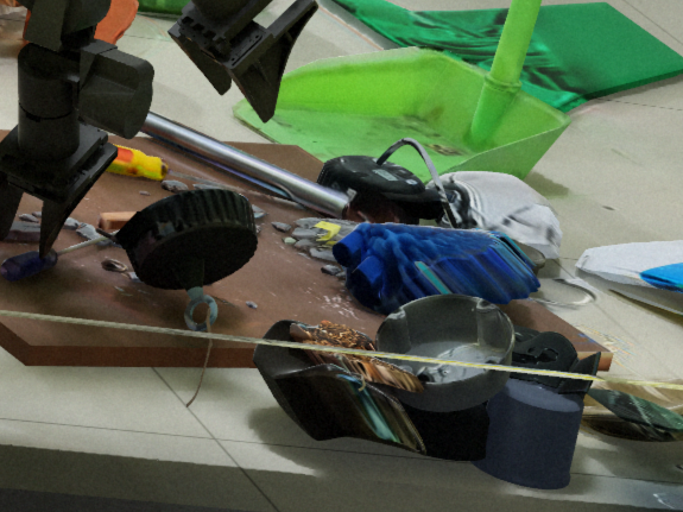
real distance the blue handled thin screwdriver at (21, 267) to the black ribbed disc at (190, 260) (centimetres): 16
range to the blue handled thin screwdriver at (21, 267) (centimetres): 439
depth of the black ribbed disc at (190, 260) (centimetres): 441
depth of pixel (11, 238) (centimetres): 450
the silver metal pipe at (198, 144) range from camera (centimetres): 493
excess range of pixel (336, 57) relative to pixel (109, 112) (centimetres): 103
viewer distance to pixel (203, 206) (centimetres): 438
